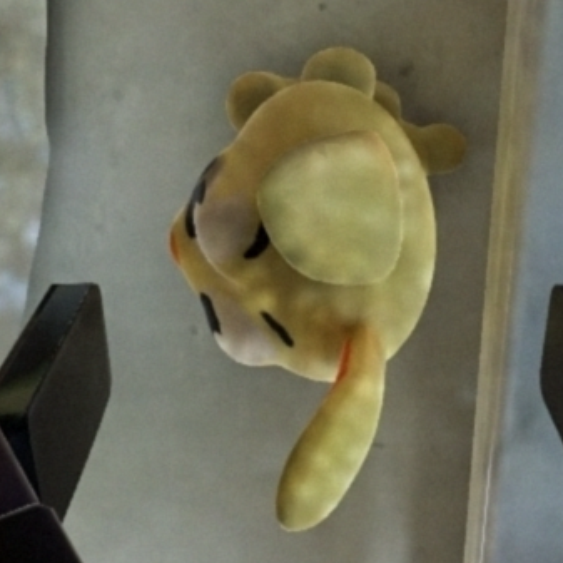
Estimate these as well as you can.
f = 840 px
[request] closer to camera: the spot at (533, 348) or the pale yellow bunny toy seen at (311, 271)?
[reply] The pale yellow bunny toy seen at (311, 271) is closer to the camera.
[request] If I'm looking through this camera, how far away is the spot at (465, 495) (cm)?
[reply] Estimated at 28.8 cm.
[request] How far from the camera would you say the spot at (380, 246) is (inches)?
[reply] Roughly 4.6 in from the viewpoint.
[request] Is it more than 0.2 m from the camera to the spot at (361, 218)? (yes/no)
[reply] No.
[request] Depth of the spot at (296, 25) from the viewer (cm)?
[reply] It's 21.8 cm away.
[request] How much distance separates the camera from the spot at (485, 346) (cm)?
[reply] The camera is 19.0 cm from the spot at (485, 346).
